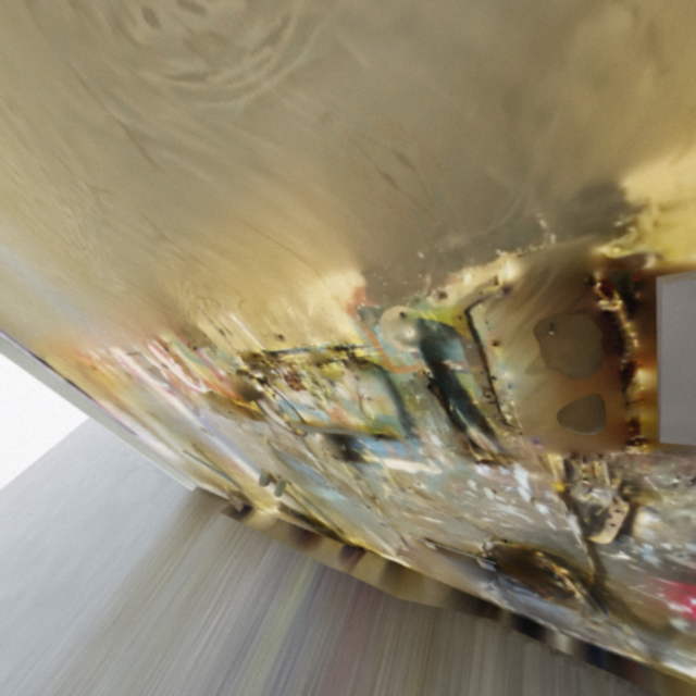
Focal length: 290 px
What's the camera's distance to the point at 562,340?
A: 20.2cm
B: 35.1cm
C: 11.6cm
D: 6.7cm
B

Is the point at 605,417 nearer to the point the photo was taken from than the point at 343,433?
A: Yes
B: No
A

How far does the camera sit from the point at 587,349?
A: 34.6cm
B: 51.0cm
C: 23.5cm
A

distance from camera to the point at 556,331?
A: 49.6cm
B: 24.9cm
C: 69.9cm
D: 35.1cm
D

